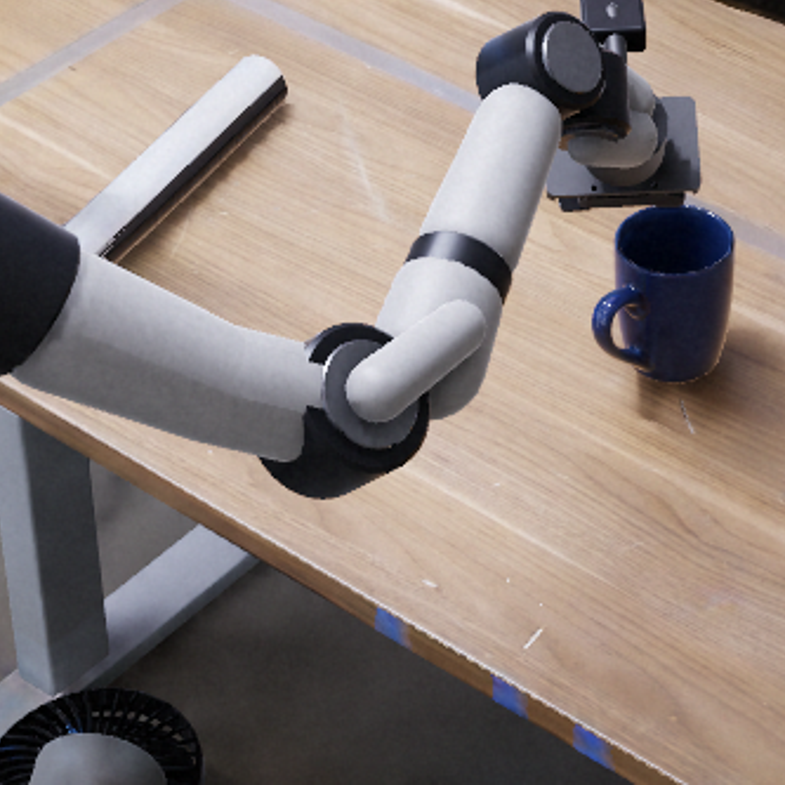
Could you tell me whether the dark blue cup located at <691, 255> would fit into a gap 5.4 cm wide? Write 1 for yes and 0 for no. 0
What's the as-the-crow-flies distance from the long white roll located at <180, 163> to the dark blue cup located at <691, 255>? Reply in plain English. Just about 41 cm.
What distance is the dark blue cup located at <691, 255> from the camera at? Reply in plain English. Maybe 250 cm.
What would the dark blue cup located at <691, 255> measure tip to tip? Reply in plain English. I make the dark blue cup located at <691, 255> about 12 cm.
